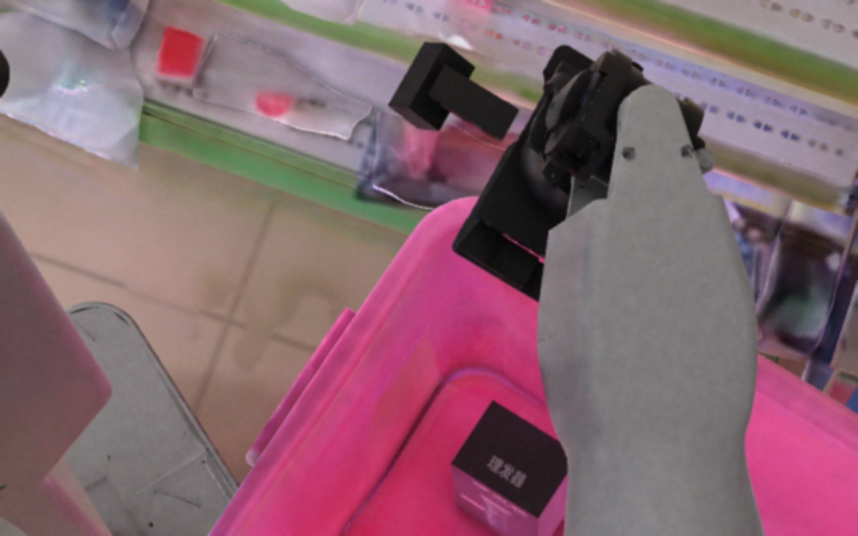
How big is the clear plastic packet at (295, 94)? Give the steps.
True span ≈ 17.0 cm
Opposite edges: (202, 63), (364, 117)
Span in pixels = √((364 − 202)² + (117 − 63)²) = 171 px
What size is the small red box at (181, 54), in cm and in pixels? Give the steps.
True span ≈ 5.3 cm
Opposite edges: (171, 82), (190, 33)
Span in pixels = √((190 − 171)² + (82 − 33)²) = 53 px
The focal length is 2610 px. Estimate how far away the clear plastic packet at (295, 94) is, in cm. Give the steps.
Distance from the camera = focal length × true span ÷ span in pixels = 2610 × 17.0 ÷ 171 = 259.5 cm
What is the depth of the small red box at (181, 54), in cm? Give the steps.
Distance from the camera = focal length × true span ÷ span in pixels = 2610 × 5.3 ÷ 53 = 261.0 cm
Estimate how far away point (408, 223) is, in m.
2.594
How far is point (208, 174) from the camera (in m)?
2.760
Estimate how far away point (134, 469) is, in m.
2.420
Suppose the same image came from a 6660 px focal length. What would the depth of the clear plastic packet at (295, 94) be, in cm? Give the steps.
Distance from the camera = focal length × true span ÷ span in pixels = 6660 × 17.0 ÷ 171 = 662.1 cm
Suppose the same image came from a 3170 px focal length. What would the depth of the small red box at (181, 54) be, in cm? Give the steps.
Distance from the camera = focal length × true span ÷ span in pixels = 3170 × 5.3 ÷ 53 = 317.0 cm
